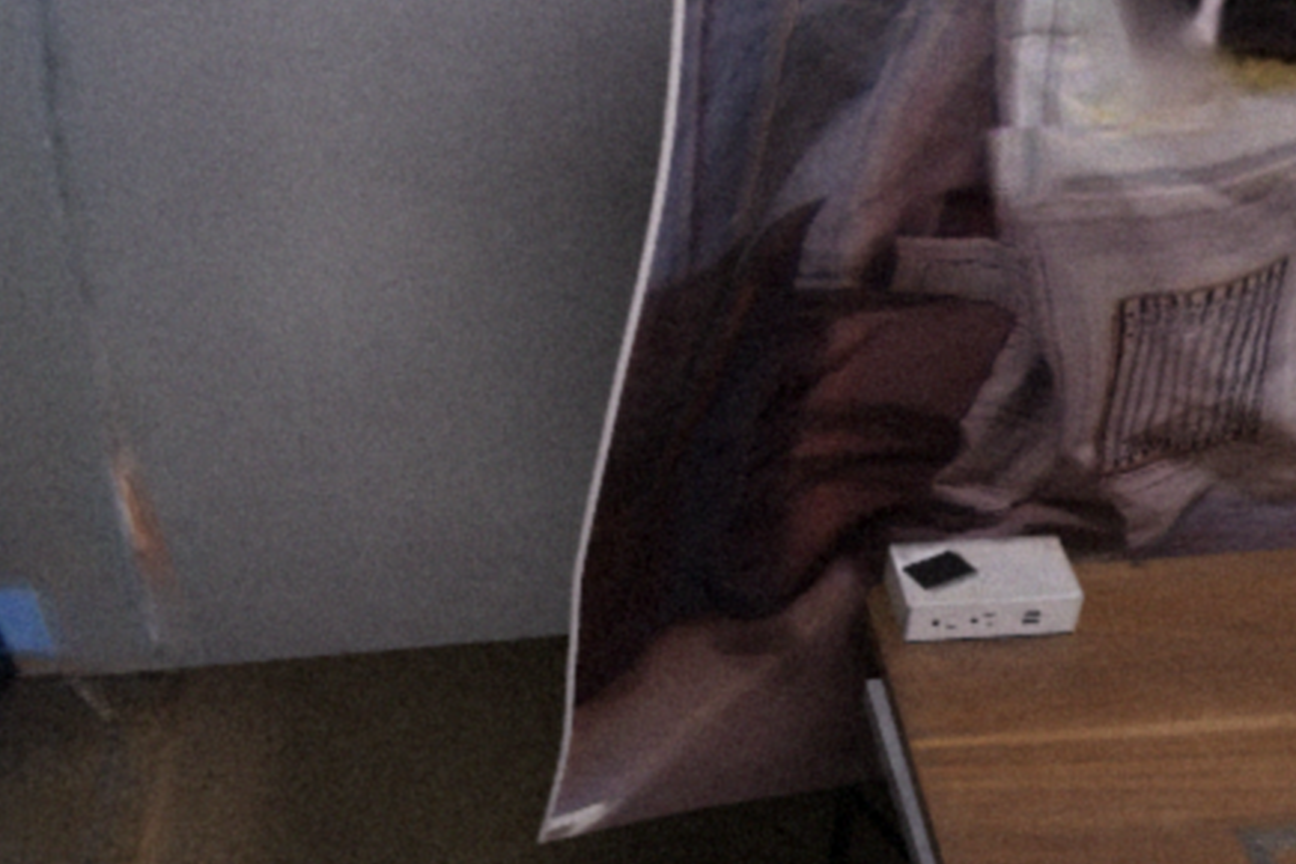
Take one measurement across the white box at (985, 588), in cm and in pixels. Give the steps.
True size ≈ 14.9 cm
Opposite edges: (888, 594), (1077, 583)
Apparent size = √((1077 − 888)² + (594 − 583)²) = 189 px
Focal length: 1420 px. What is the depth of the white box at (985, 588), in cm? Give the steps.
Distance = focal length × true size / apparent size = 1420 × 14.9 / 189 = 111.9 cm
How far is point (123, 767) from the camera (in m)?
2.177
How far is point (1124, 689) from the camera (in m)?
1.120
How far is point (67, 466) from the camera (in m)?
2.019
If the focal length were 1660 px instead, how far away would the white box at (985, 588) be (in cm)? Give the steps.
Distance = focal length × true size / apparent size = 1660 × 14.9 / 189 = 130.9 cm
